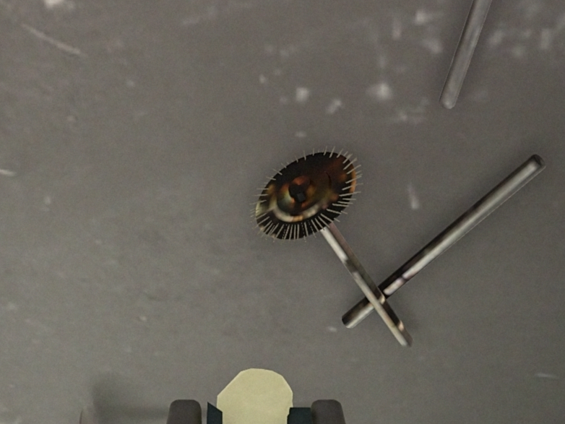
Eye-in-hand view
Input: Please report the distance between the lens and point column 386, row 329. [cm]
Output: Maybe 18.3 cm.
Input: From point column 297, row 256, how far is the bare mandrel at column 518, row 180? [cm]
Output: Just about 3.9 cm.
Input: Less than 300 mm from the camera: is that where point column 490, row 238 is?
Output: yes
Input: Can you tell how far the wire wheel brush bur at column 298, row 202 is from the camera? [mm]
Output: That's 153 mm.
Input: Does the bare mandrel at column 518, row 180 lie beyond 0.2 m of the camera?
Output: no
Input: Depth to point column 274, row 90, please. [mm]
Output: That's 156 mm.
